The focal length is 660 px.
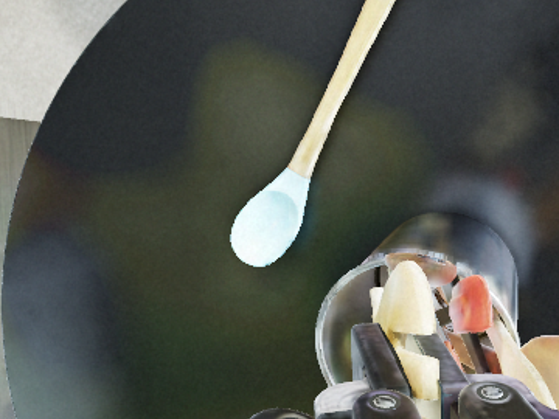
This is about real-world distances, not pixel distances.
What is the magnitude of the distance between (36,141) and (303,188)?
31.8 centimetres

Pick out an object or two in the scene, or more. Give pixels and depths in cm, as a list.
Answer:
- light wooden utensil (398, 300): 15.6 cm
- small red scraper (468, 318): 41.2 cm
- blue spoon (263, 233): 64.0 cm

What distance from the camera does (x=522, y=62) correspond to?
53.9 centimetres

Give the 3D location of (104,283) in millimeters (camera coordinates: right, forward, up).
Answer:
(-197, 749, -83)

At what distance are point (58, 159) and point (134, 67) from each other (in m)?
0.144

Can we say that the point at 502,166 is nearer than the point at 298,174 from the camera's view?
Yes

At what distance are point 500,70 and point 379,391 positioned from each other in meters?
0.477

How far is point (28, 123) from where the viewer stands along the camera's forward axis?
1.683 meters

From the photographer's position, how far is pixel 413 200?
598 millimetres

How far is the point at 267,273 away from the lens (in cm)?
67.0

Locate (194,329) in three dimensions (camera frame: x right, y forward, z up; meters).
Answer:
(-0.092, 0.719, -0.131)

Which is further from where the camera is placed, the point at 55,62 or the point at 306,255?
the point at 55,62

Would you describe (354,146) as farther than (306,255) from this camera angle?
No

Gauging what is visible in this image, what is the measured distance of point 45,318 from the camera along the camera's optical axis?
79.4cm

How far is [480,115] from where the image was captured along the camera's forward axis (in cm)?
56.0

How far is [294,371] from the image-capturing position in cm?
68.6

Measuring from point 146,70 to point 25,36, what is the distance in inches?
43.63

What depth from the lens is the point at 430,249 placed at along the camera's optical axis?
47.2 centimetres
